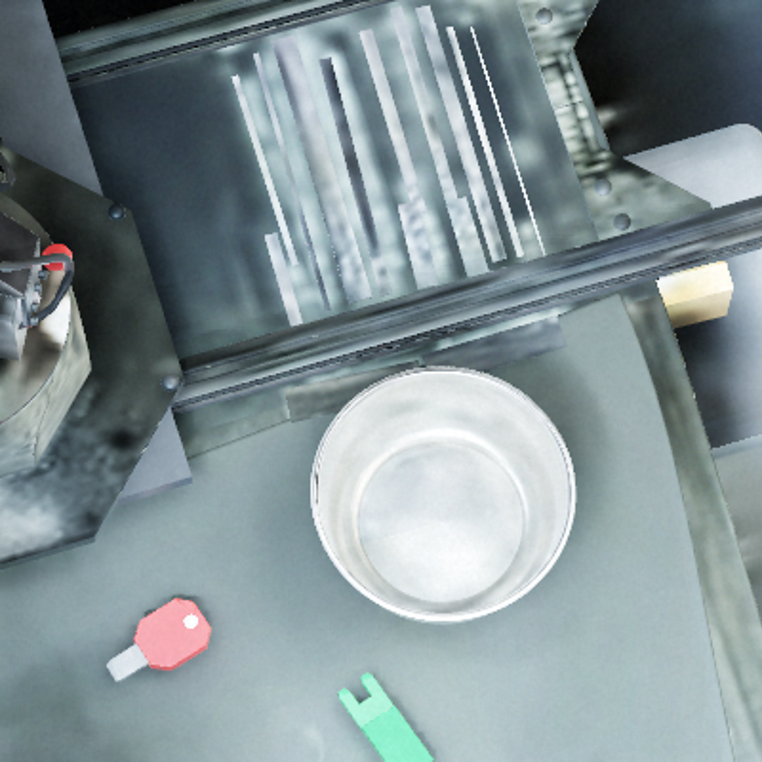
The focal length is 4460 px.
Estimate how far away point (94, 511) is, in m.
2.012
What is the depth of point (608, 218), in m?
2.094
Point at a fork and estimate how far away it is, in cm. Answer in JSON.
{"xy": [376, 719], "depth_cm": 201.0}
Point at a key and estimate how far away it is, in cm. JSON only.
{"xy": [160, 646], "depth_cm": 201.6}
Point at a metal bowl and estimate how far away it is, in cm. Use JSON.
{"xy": [433, 545], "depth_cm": 204.3}
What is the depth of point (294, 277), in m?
2.080
